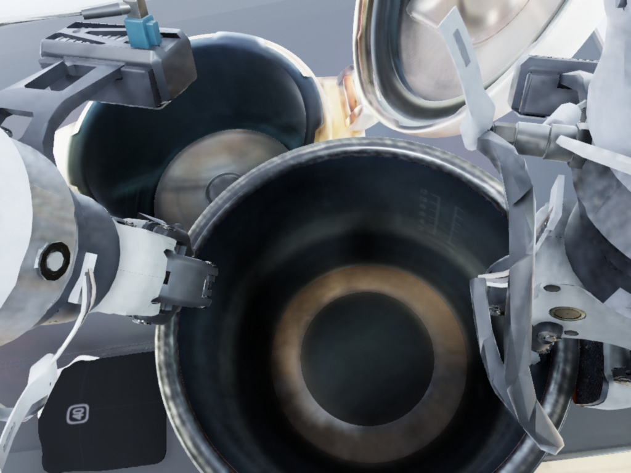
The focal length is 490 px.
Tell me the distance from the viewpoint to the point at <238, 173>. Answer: approx. 593 mm
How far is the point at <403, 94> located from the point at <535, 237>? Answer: approx. 330 mm
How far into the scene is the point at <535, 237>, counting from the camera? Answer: approx. 103 mm
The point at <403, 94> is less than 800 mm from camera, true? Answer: yep
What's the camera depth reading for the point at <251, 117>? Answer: approx. 639 mm
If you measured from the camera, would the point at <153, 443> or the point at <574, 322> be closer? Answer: the point at <574, 322>
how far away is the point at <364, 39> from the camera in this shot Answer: approx. 466 mm
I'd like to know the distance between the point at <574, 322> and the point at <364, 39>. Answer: approx. 356 mm
